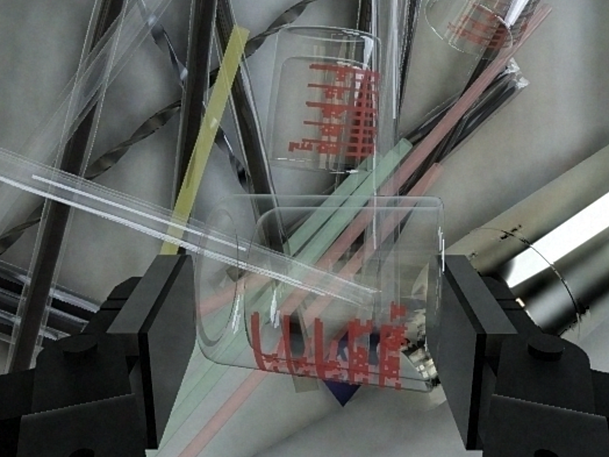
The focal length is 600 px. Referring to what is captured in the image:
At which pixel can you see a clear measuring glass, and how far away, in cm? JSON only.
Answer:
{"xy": [385, 275], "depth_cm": 12.0}

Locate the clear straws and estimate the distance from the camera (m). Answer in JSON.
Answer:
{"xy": [28, 173], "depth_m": 0.181}

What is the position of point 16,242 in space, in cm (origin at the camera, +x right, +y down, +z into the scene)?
(-10.0, 0.5, 21.1)

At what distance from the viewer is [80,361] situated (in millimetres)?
87

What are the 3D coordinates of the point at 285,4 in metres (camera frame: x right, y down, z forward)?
(-0.008, -0.091, 0.241)

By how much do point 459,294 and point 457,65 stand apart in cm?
21.5

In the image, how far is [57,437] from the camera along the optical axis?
0.063 metres

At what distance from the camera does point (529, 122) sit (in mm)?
335

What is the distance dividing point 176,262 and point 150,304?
19 millimetres

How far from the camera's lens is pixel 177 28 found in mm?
221

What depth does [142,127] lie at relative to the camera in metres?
0.220

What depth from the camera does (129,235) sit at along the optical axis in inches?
9.10

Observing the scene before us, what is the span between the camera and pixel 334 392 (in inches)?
11.88

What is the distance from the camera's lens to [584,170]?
31.9 centimetres

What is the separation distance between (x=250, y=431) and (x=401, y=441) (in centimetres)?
7.0
